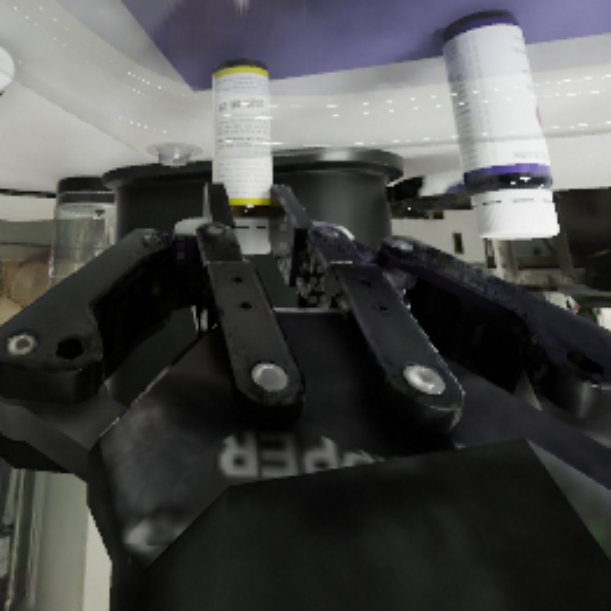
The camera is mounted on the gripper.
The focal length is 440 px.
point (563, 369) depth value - 109 mm.
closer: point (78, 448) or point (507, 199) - Point (78, 448).
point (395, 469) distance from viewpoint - 56 mm.
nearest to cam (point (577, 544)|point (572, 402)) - Point (577, 544).
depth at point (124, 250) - 109 mm.
